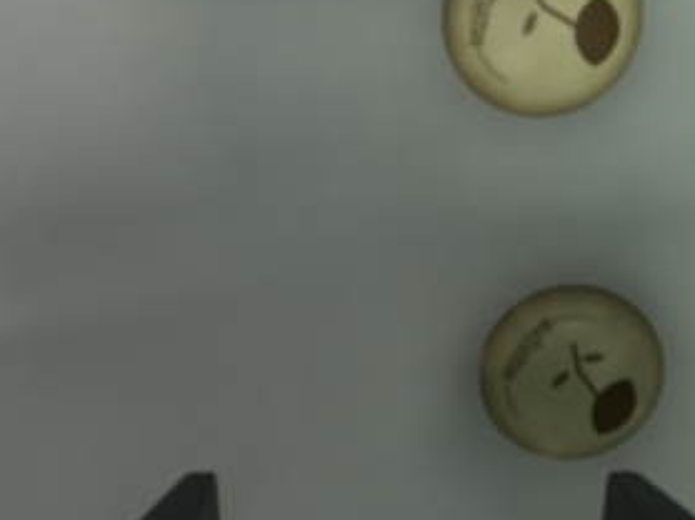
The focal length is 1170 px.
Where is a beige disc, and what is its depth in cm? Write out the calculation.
Position in the image: (543, 13)
Opposite edges: (442, 16), (641, 16)
Size in pixels = 641 - 442 = 199 px
True size ≈ 2.5 cm
Distance = focal length · true size / size in pixels = 1170 · 2.5 / 199 = 14.7 cm
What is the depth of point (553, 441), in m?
0.158
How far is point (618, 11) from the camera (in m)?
0.144
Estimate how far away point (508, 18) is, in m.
0.144
